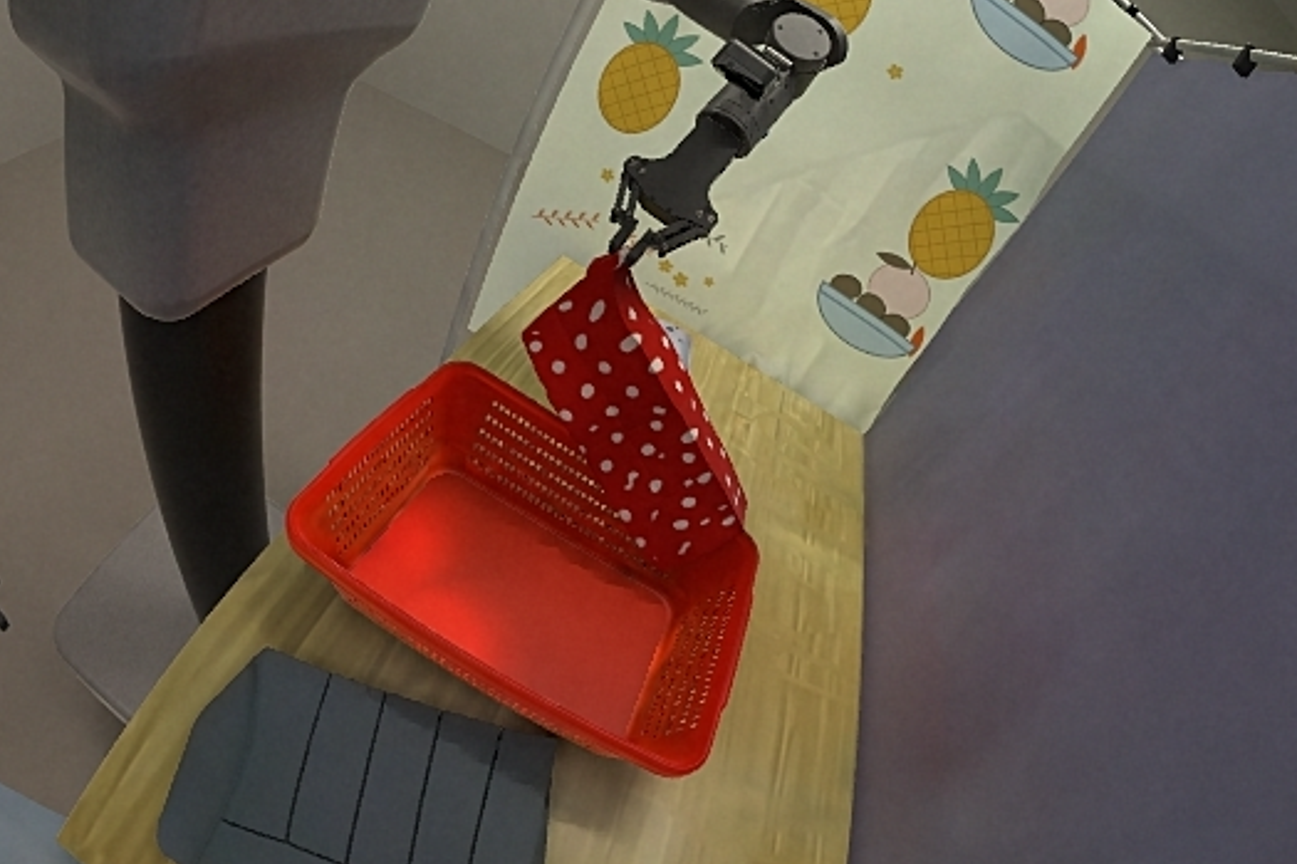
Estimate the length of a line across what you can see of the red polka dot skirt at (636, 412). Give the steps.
Real size ≈ 11.6 cm
Opposite edges: (574, 442), (692, 386)
Size in pixels = √((692 - 574)² + (442 - 386)²) = 131 px
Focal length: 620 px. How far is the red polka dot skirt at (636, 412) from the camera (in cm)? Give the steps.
Distance = focal length × real size / size in pixels = 620 × 11.6 / 131 = 54.9 cm
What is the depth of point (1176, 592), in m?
0.34
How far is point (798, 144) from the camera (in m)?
0.85
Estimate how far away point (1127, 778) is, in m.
0.29
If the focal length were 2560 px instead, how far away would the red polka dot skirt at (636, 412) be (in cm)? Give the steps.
Distance = focal length × real size / size in pixels = 2560 × 11.6 / 131 = 226.7 cm
